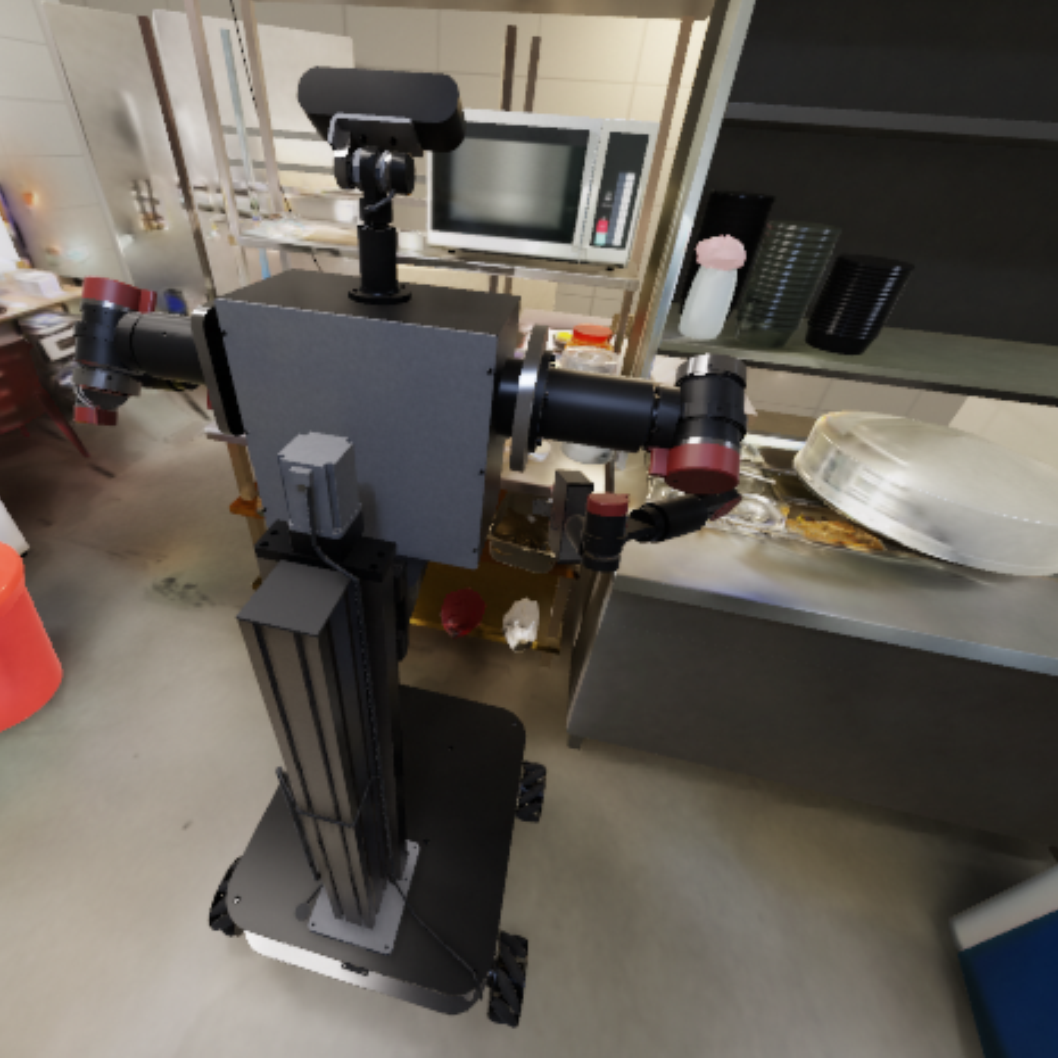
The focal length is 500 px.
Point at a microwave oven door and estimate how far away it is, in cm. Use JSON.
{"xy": [522, 167], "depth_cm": 117.4}
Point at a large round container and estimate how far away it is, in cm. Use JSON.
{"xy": [1027, 506], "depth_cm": 107.1}
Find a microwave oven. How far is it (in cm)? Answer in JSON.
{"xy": [626, 149], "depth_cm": 111.5}
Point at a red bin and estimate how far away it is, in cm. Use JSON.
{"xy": [5, 667], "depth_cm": 145.4}
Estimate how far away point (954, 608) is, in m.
1.083
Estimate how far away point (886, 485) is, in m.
1.159
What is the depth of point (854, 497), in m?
1.223
